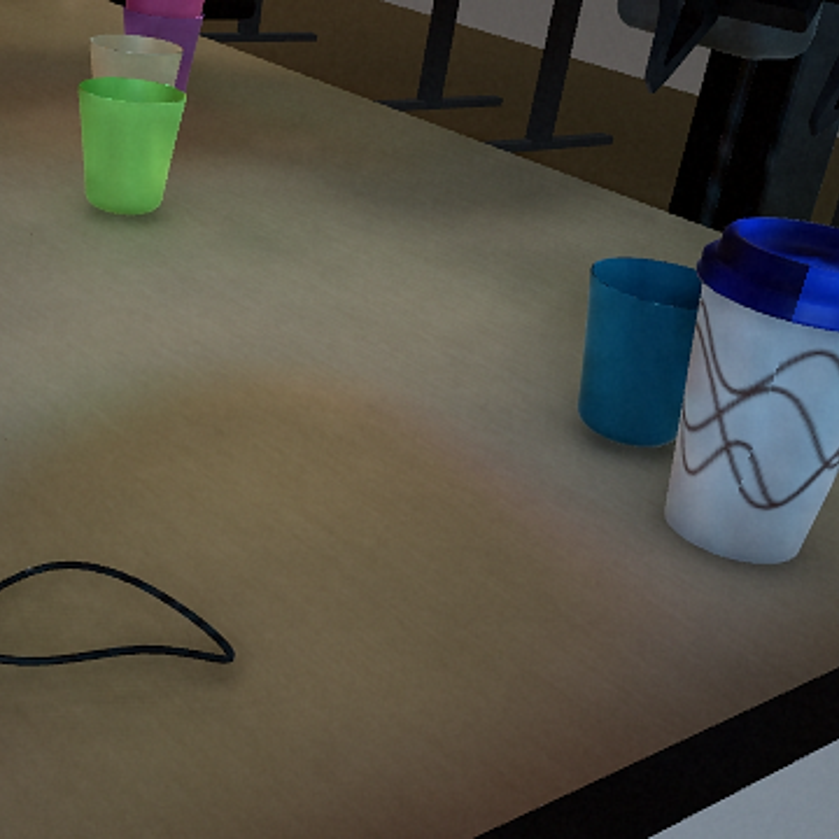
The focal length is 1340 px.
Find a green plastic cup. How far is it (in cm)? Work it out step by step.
Pixel: (134, 154)
Edges: (82, 145), (174, 145)
Apparent size = 174 - 82 = 92 px
Actual size ≈ 6.6 cm
Distance from the camera = focal length · actual size / apparent size = 1340 · 6.6 / 92 = 96.1 cm
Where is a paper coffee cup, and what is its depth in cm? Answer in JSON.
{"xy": [756, 395], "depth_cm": 58.0}
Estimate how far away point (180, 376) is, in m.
0.73
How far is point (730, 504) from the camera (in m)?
0.61
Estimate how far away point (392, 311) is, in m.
0.86
